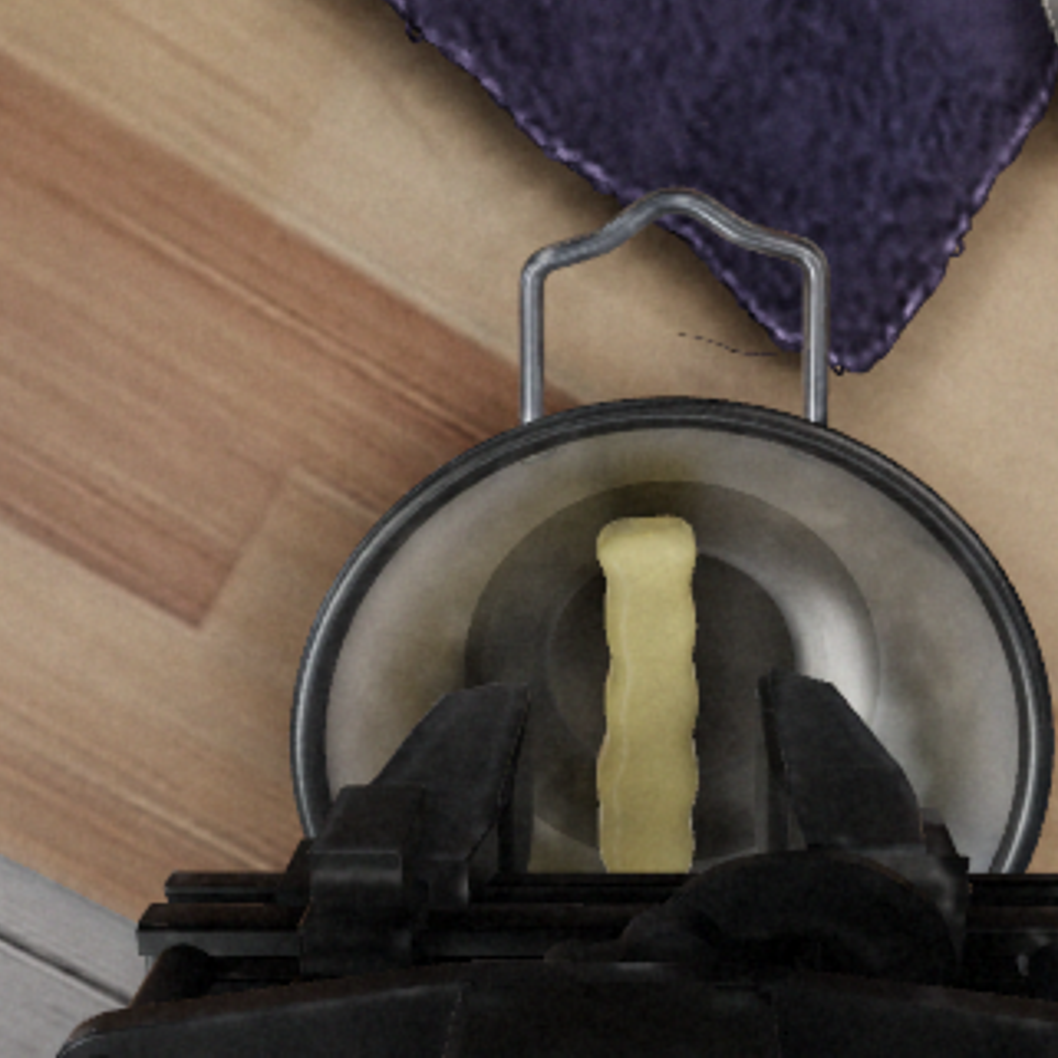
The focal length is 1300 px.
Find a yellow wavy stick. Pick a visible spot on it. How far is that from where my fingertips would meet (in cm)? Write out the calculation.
Where the fingertips would meet: at (644, 741), depth ≈ 18.0 cm
Yellow wavy stick: at (641, 700), depth ≈ 18.0 cm
Forward = object depth - fingertip depth = 18.0 - 18.0 = 0.0 cm
Right of the fingertips ≈ -0.1 cm
Down from the fingertips ≈ -0.6 cm
Total distance = √(forward² + right² + down²) = √(0.0² + (-0.1)² + (-0.6)²) = 0.6 cm
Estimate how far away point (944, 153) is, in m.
0.17
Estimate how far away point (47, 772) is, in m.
0.20
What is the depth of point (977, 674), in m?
0.17
